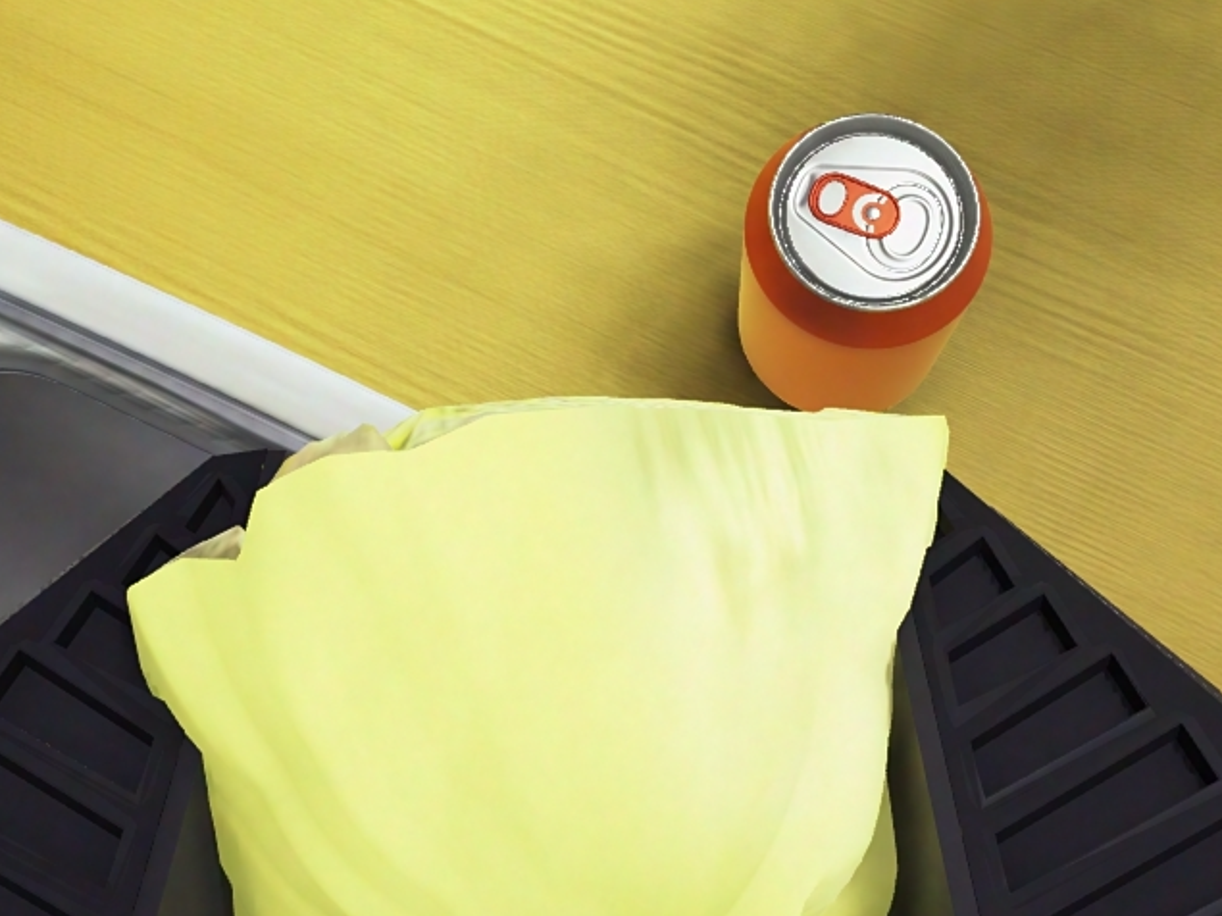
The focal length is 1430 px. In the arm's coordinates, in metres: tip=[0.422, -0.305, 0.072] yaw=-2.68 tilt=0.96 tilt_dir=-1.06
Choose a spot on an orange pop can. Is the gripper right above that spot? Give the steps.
Orange pop can: pixel (891, 201)
Spot straight below the gripper: (640, 658)
Error right in the image ≈ 0.058 m
Error up in the image ≈ 0.123 m
Image right, in the arm's axes = (cos(yaw), sin(yaw)) = (cos(-2.68), sin(-2.68)) = (-0.895, -0.445)
Image up, in the arm's axes = (-sin(yaw), cos(yaw)) = (0.445, -0.895)
Move = error right * image right + error up * image up = 0.058 * (-0.895, -0.445) + 0.123 * (0.445, -0.895) = (0.003, -0.136) m
New position = tip + move = (0.422, -0.305) + (0.003, -0.136) = (0.425, -0.441) m
Length of the move = sqrt(0.003^2 + (-0.136)^2) = 0.136 m
Lined up (within 0.02 m)? 0.136 >= 0.02, so no
